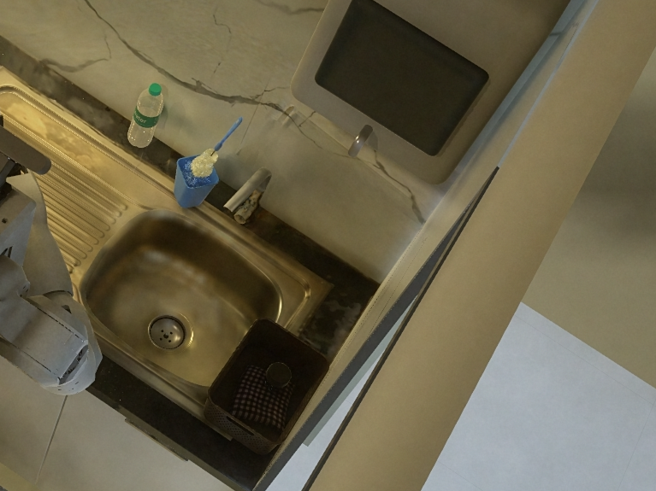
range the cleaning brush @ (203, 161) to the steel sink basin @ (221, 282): 1.2 ft.
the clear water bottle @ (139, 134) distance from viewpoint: 9.8 ft.
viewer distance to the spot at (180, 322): 10.0 ft.
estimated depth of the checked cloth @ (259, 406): 9.1 ft.
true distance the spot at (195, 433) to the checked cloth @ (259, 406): 0.5 ft.
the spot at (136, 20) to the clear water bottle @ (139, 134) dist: 1.0 ft.
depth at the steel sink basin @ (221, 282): 10.1 ft.
